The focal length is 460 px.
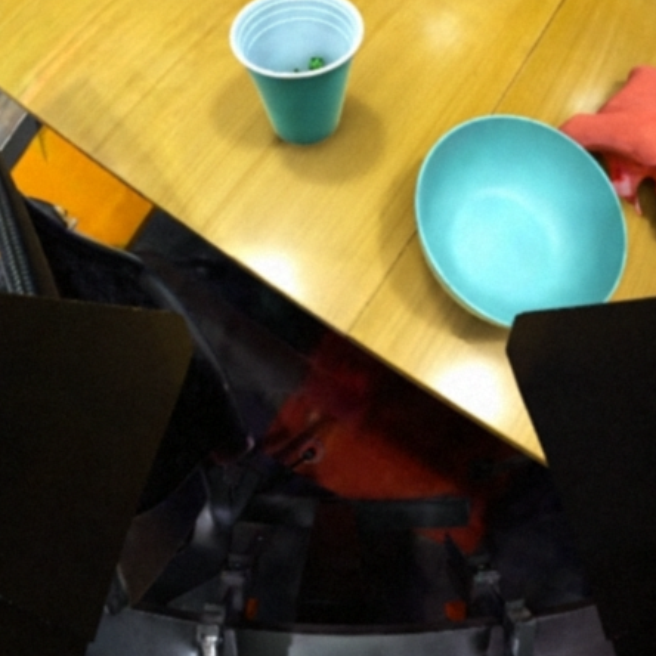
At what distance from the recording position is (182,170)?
0.381m

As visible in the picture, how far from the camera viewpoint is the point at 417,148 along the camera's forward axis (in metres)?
0.379

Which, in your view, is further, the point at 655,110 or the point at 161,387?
the point at 655,110

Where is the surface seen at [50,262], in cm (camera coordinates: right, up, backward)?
(-29.5, 6.2, -42.0)

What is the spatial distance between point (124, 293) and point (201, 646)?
0.481m

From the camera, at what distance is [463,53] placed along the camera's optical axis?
0.396 m

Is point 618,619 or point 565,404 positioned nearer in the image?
point 618,619

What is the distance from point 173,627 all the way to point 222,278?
0.932 metres

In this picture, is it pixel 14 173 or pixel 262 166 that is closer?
pixel 262 166

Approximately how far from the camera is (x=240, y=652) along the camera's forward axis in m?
0.277

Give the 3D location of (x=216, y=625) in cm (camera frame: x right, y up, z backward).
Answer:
(-7.1, -18.9, -24.1)

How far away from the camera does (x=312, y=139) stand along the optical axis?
0.370m

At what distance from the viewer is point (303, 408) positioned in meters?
1.079

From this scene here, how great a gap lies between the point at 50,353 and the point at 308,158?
36.1cm

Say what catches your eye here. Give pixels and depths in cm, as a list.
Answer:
- teal bowl [531, 232]: 36.2 cm
- teal cup [269, 27]: 30.4 cm

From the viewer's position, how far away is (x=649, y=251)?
1.179 ft

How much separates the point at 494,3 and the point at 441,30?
93 mm

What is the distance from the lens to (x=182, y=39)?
407mm
